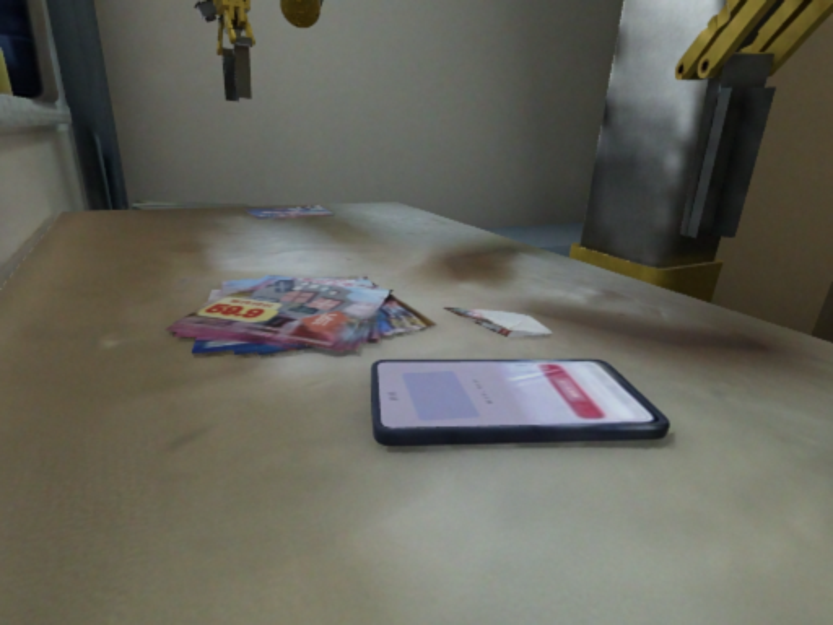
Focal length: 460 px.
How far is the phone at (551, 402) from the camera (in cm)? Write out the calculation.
Real span ≈ 16.2 cm
Edge pixels: (370, 402), (652, 402)
Apparent span = 652 - 370 = 282 px
Distance = focal length · real span / apparent span = 460 · 16.2 / 282 = 26.4 cm
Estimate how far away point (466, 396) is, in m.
0.261
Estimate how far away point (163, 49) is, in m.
1.610
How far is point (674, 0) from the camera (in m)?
0.538
